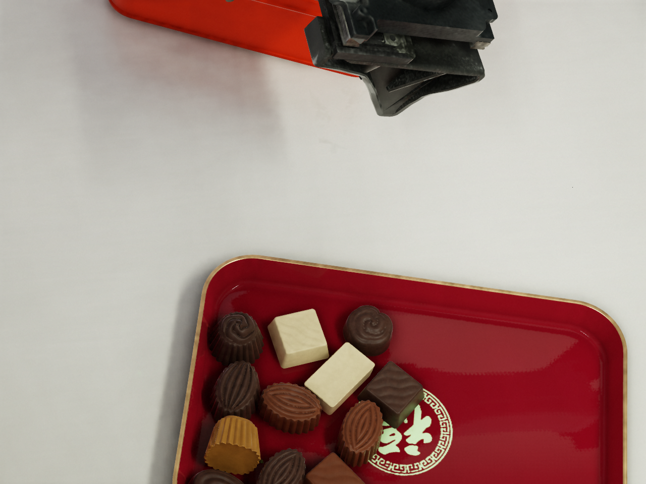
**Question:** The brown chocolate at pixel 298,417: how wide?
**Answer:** 3.4 centimetres

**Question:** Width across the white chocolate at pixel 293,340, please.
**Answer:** 2.9 centimetres

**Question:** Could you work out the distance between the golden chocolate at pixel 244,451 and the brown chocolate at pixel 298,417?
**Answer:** 3.7 centimetres

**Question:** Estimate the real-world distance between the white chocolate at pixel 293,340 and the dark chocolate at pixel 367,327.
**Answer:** 4.2 centimetres

